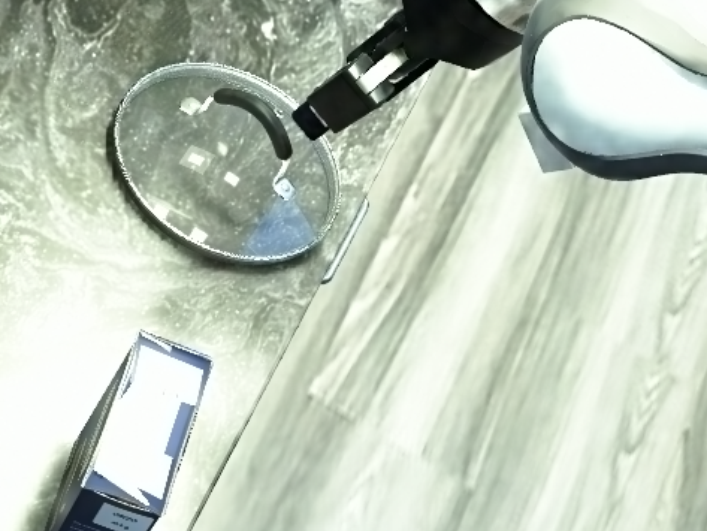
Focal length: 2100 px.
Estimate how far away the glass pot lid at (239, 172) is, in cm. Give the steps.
True size ~ 16.6 cm
Opposite edges: (124, 96), (327, 231)
Apparent size = sqrt((327 - 124)**2 + (231 - 96)**2) = 244 px
Depth = focal length * true size / apparent size = 2100 * 16.6 / 244 = 142.9 cm
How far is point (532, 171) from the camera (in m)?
2.904
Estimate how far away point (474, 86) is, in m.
2.951
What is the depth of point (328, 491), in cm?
242.6
